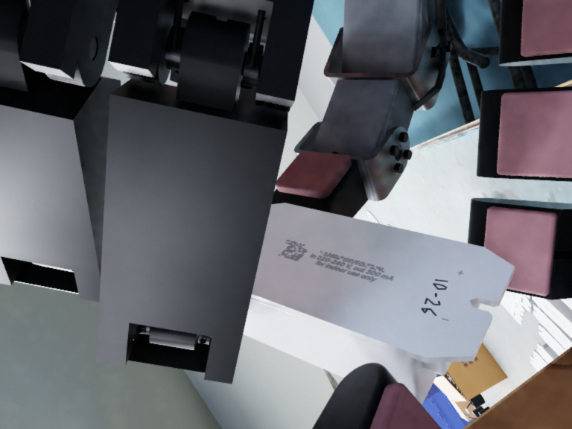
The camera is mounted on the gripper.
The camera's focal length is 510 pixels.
point (x=563, y=142) depth from viewpoint:
14 centimetres
camera-to-point (x=555, y=245) distance:
14 centimetres
point (x=98, y=198) depth from viewpoint:
10 centimetres
point (x=86, y=180) depth estimate:
9 centimetres
